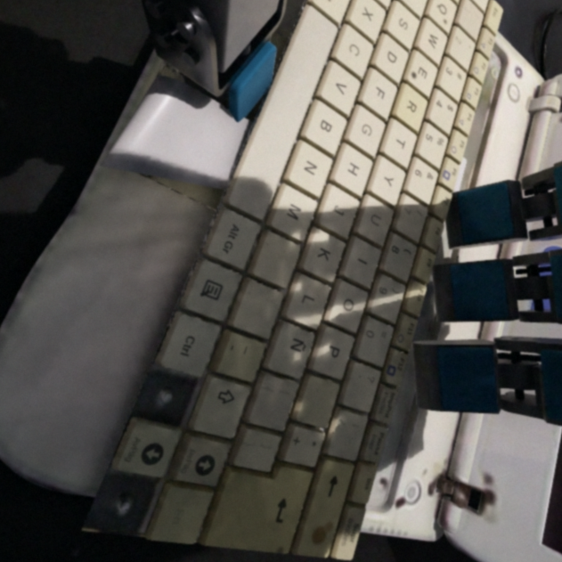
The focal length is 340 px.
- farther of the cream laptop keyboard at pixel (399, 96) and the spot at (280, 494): the cream laptop keyboard at pixel (399, 96)
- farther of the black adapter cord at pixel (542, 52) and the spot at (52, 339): the black adapter cord at pixel (542, 52)
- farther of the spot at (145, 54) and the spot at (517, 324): the spot at (517, 324)
